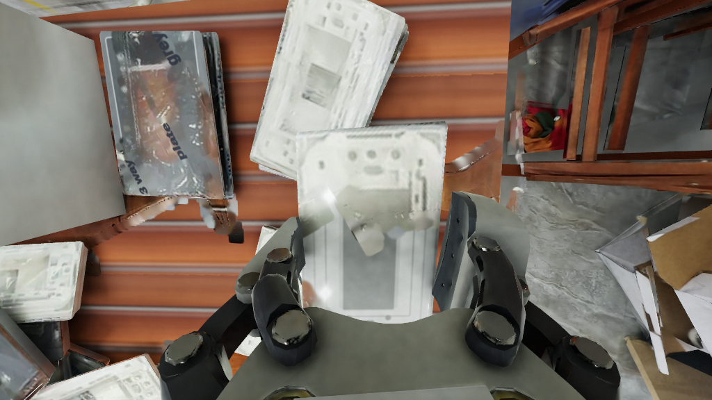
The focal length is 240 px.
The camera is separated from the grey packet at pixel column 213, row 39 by 18.8 cm.
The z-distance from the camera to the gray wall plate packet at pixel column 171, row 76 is 18.1 cm.
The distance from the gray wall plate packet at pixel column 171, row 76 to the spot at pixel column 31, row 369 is 25.9 cm.
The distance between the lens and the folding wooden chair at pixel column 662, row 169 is 37.6 cm.
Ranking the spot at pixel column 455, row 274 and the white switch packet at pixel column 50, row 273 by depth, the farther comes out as the white switch packet at pixel column 50, row 273.
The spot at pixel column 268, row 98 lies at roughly 16.7 cm from the camera.
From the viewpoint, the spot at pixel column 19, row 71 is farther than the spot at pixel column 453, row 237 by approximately 5.5 cm.
